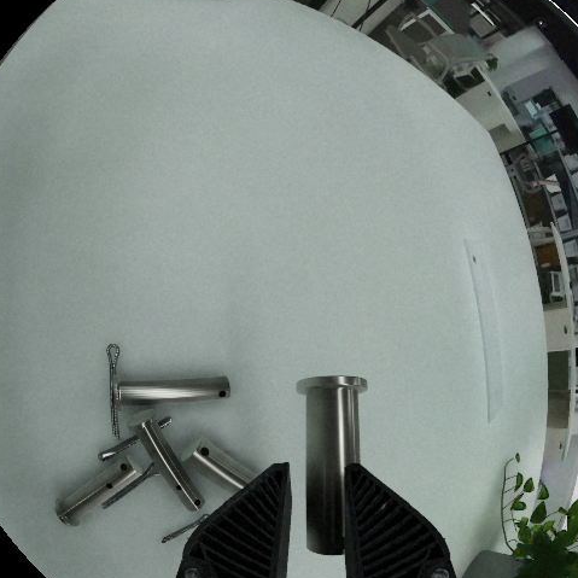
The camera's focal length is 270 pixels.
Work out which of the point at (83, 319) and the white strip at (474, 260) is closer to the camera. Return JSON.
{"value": "point at (83, 319)"}
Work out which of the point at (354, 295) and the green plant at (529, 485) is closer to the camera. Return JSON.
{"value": "point at (354, 295)"}
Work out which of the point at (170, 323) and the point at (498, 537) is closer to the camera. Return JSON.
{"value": "point at (170, 323)"}
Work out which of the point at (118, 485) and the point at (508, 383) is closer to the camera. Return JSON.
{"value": "point at (118, 485)"}
